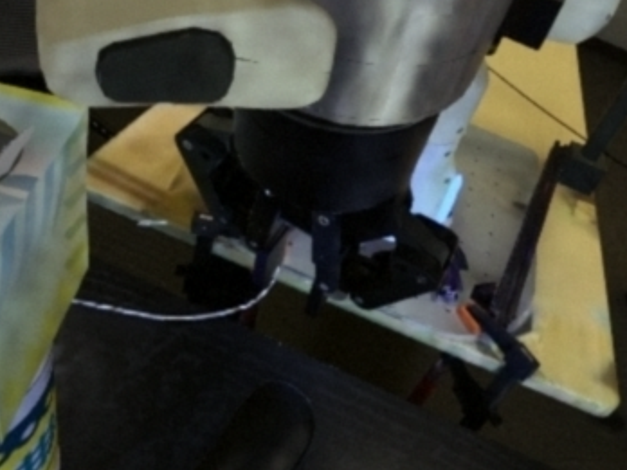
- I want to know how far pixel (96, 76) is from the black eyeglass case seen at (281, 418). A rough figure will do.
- around 44 centimeters
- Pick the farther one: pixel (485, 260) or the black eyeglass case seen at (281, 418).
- pixel (485, 260)
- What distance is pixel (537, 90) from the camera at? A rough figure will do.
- around 113 centimeters
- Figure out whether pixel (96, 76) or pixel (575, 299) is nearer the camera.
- pixel (96, 76)
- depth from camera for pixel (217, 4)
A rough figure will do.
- around 12 centimeters
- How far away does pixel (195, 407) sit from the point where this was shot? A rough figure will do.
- around 57 centimeters
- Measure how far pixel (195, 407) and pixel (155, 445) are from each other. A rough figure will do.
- around 4 centimeters
